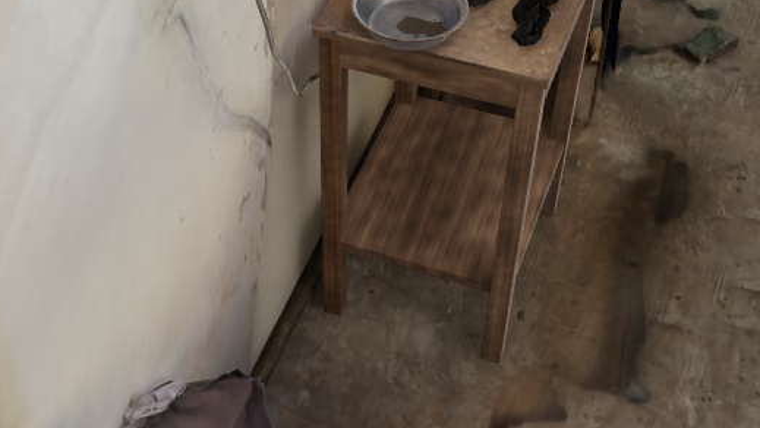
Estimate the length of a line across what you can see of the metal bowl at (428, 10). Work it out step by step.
True span ≈ 18.7 cm
Opposite edges: (352, 11), (468, 11)
Span in the image = 468 - 352 = 116 px
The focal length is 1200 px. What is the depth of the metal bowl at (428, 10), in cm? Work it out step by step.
Depth = focal length · true span / span in the image = 1200 · 18.7 / 116 = 193.4 cm
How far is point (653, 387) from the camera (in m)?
2.372
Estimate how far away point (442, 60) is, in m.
1.922
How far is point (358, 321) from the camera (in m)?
2.509
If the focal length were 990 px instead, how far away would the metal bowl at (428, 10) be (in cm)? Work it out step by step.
Depth = focal length · true span / span in the image = 990 · 18.7 / 116 = 159.6 cm
